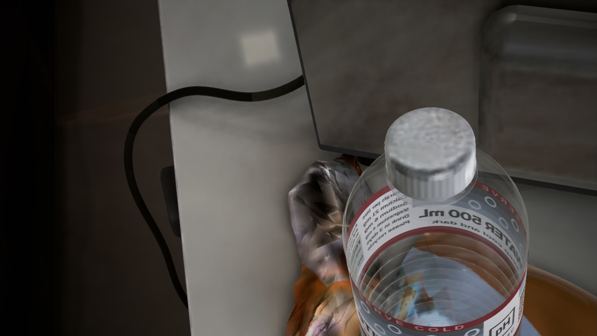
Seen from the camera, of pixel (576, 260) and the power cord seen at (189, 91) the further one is the power cord seen at (189, 91).
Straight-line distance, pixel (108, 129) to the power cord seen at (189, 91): 1082 mm.
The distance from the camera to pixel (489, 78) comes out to 370 mm.
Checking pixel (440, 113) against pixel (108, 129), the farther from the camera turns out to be pixel (108, 129).
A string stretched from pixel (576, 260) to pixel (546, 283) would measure 45 mm.
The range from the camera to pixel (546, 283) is 417 mm.
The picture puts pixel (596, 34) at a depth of 346 mm.
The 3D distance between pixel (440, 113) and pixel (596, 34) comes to 108 mm.
